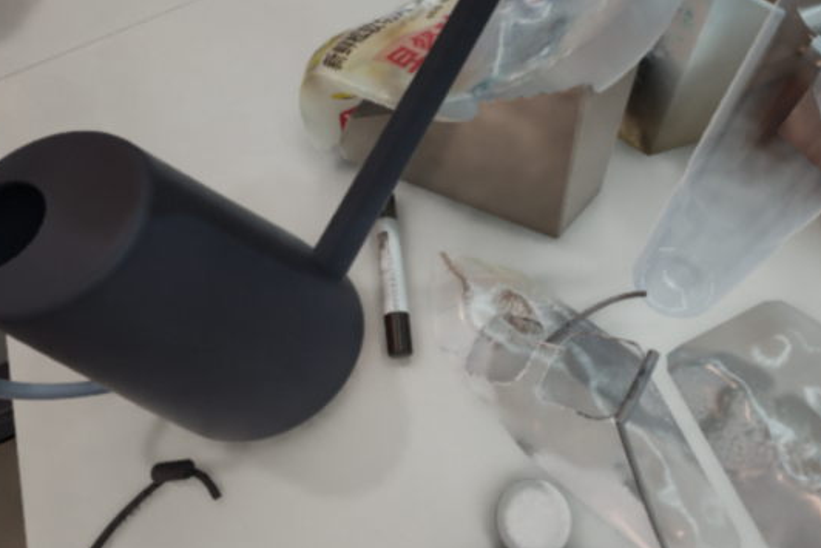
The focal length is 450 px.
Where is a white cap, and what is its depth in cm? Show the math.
Location: (525, 531)
Edges: (495, 520), (570, 520)
Apparent size = 570 - 495 = 75 px
Actual size ≈ 4.3 cm
Depth = focal length * actual size / apparent size = 450 * 4.3 / 75 = 25.8 cm
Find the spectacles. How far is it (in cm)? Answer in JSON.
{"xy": [599, 361], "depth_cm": 23.8}
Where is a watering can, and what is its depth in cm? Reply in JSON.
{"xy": [39, 235], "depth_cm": 16.3}
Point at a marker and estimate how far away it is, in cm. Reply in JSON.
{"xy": [392, 287], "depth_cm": 31.8}
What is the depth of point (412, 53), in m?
0.286
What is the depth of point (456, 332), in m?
0.316
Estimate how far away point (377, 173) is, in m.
0.239
